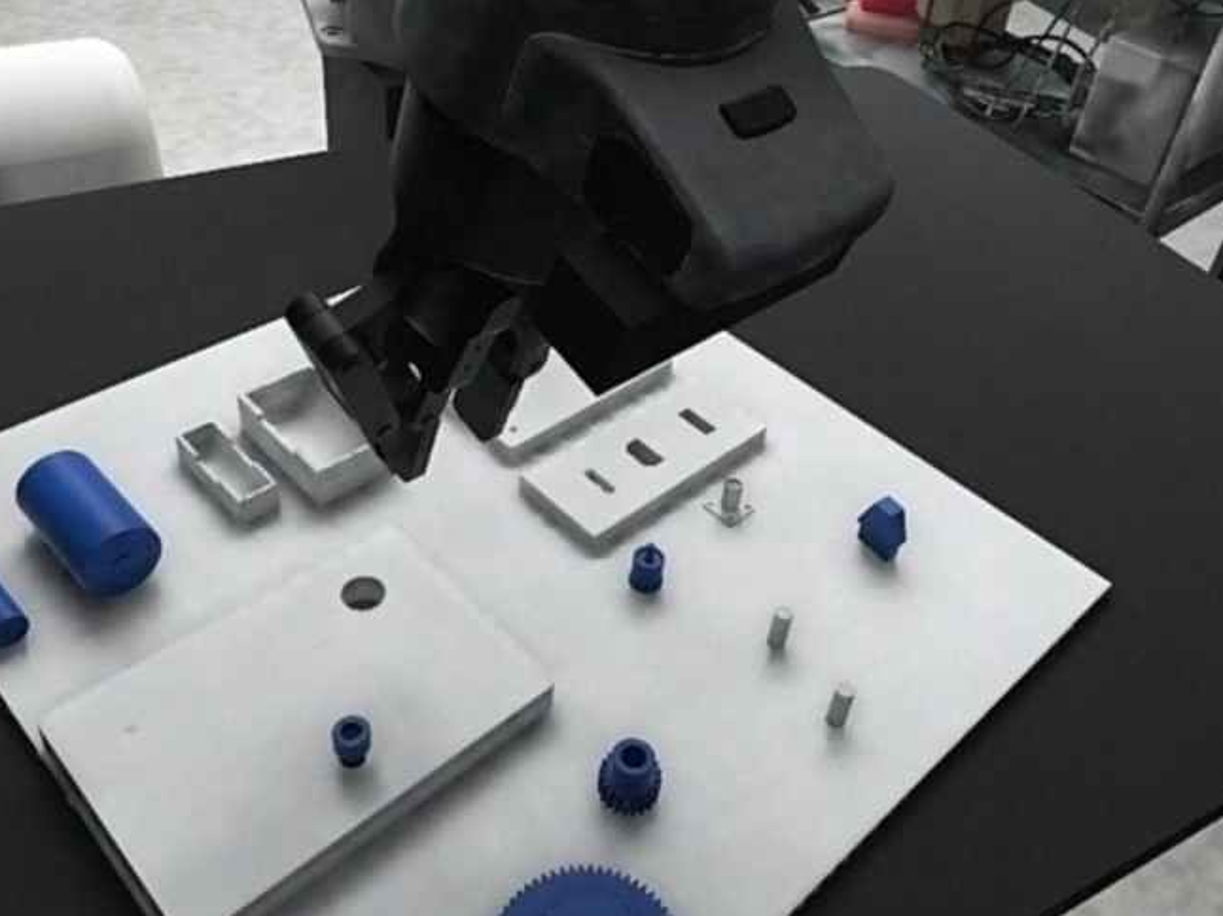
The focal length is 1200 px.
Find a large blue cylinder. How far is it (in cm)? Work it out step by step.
Pixel: (80, 504)
Edges: (34, 463), (140, 582)
Span in pixels = √((140 - 34)² + (582 - 463)²) = 159 px
True span ≈ 6.6 cm
Distance from the camera = focal length · true span / span in pixels = 1200 · 6.6 / 159 = 49.8 cm
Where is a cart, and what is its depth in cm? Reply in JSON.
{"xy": [966, 80], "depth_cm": 176.7}
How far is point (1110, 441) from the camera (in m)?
0.624
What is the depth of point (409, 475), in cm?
41.8
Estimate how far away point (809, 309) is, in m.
0.694
